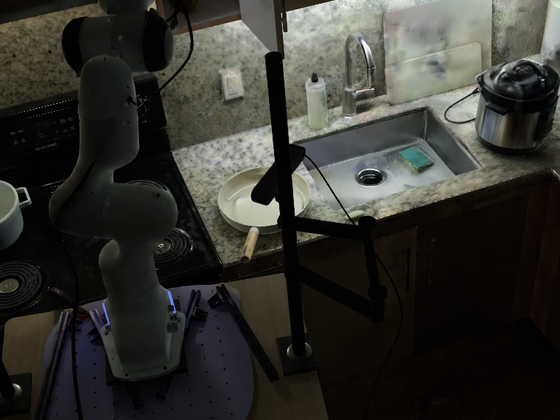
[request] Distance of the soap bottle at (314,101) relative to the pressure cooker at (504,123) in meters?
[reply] 0.62 meters
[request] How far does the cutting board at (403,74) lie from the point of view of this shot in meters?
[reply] 3.11 meters
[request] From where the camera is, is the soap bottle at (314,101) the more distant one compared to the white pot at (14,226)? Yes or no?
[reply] yes
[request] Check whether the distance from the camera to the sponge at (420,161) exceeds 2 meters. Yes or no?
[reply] yes
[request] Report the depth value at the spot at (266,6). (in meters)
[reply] 2.27 meters
